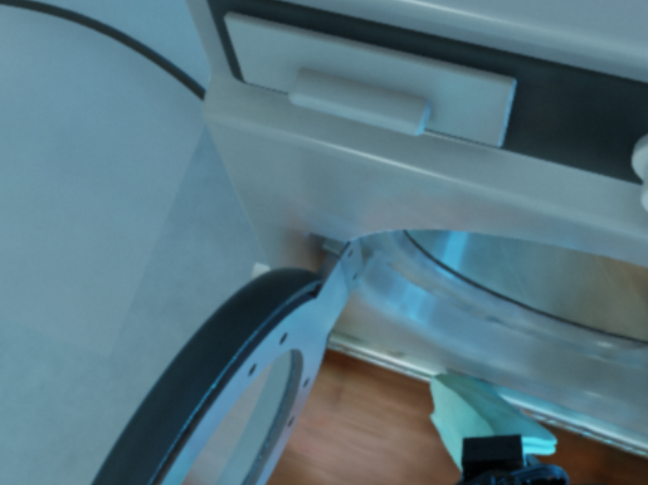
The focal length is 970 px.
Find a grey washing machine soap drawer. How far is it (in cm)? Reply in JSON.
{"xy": [327, 60], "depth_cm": 34.2}
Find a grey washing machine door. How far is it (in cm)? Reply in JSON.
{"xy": [256, 403], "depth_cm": 51.9}
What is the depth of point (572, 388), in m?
0.614
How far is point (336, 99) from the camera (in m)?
0.346
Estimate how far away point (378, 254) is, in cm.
58.5
